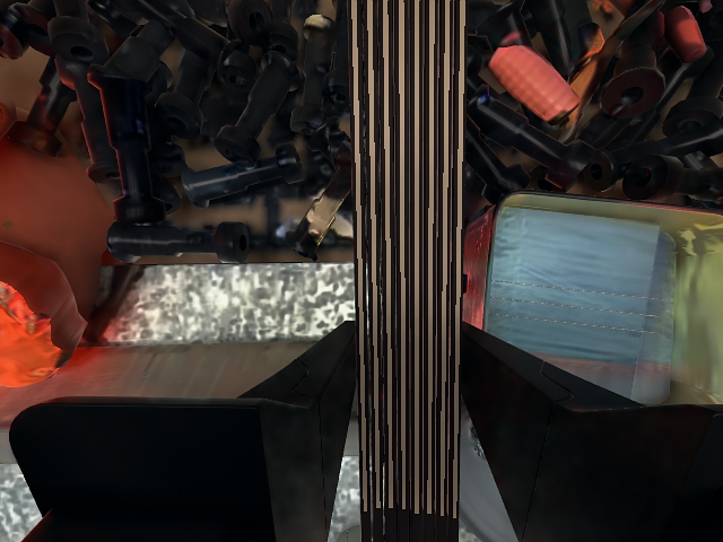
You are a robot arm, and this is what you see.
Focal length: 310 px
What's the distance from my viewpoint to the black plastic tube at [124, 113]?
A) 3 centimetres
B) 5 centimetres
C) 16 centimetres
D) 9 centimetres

C

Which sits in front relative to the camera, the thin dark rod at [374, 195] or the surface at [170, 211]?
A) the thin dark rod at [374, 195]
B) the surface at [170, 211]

A

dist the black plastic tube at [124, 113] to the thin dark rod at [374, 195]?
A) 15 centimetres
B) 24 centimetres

A

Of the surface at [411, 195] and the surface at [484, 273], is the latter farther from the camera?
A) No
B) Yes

B

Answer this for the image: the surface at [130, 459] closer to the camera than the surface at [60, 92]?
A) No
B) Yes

B

